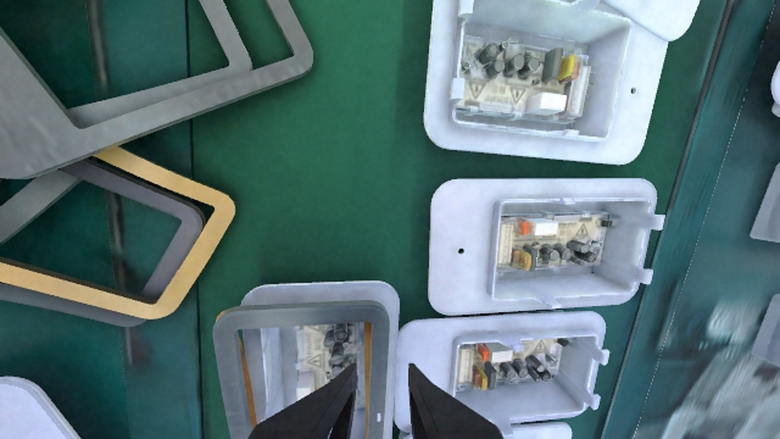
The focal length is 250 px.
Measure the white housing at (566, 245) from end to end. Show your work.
True size ≈ 16.7 cm
Opposite edges: (429, 247), (646, 245)
Size in pixels = √((646 - 429)² + (247 - 245)²) = 217 px
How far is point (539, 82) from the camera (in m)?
0.177
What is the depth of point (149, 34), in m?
0.146
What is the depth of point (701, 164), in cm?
22.8
